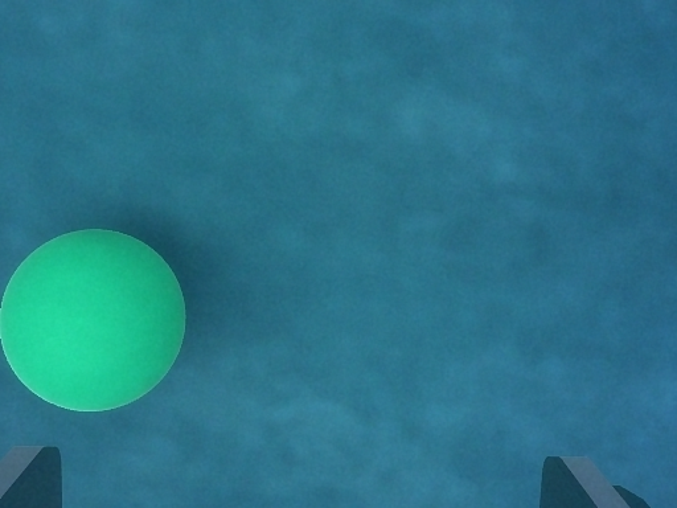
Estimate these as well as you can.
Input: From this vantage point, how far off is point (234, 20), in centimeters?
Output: 29.9 centimeters.
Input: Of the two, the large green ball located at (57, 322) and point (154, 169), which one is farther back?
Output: Point (154, 169).
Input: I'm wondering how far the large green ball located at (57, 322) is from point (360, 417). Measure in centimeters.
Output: 12.8 centimeters.
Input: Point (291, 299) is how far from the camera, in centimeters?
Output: 31.5 centimeters.
